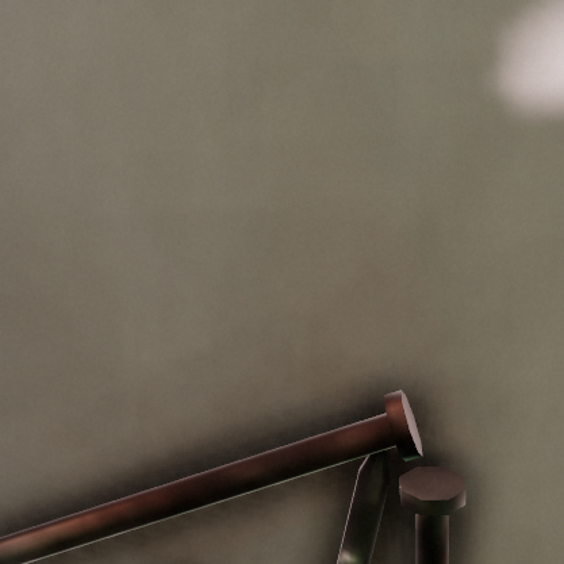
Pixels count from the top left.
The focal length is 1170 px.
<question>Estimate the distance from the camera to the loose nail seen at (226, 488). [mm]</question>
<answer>Close to 102 millimetres.</answer>
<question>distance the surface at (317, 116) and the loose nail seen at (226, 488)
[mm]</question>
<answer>approx 33 millimetres</answer>
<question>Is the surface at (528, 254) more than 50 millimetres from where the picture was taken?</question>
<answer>Yes</answer>
